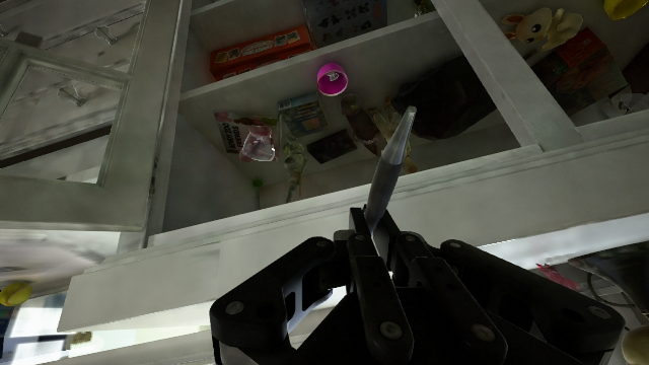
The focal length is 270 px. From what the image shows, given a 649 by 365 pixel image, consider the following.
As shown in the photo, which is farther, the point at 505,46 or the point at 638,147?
the point at 505,46

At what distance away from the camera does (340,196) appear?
12.97 inches

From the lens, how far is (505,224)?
0.247 m

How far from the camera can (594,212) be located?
0.774ft

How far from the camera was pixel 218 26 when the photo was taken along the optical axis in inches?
27.36

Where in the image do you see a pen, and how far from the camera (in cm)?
(390, 167), 10.7 cm

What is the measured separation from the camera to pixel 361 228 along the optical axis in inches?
5.56

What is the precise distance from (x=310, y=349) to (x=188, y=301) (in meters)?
0.264

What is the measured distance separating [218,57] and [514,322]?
82.2cm

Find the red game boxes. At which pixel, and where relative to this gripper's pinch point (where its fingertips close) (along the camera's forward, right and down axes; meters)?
(271,49), offset (0.530, -0.166, -0.372)

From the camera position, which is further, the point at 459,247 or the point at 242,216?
the point at 242,216

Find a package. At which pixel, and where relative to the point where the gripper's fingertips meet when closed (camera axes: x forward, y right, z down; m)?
[237, 138], offset (0.465, -0.232, -0.130)

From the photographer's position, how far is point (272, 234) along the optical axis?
29.4 cm

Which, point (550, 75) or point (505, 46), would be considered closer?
point (505, 46)

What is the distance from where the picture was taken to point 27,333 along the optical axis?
0.852 metres

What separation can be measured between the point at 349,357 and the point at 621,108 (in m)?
0.950

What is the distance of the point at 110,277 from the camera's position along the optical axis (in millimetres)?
319

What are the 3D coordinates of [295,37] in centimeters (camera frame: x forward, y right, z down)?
(70.6, -7.6, -38.0)

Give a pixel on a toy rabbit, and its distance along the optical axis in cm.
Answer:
[531, 27], 46.6 cm

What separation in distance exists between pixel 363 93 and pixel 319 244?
0.525 metres

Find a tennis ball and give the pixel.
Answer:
(16,291)

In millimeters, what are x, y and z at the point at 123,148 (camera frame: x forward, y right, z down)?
(381, -284, -48)
